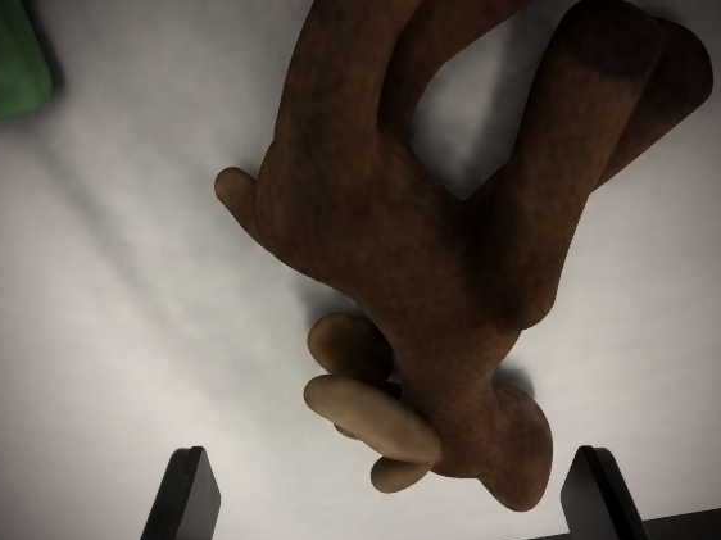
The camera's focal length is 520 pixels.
Centering the tool tip on the brown toy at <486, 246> calls for a sideways translation of three centimetres to the right.
The side offset from the fingertips to the surface at <543, 177> works out to four centimetres to the right.
The approach-axis offset between the TCP and the brown toy is five centimetres.
With the gripper as reference, the surface at <200, 350> sits to the left.
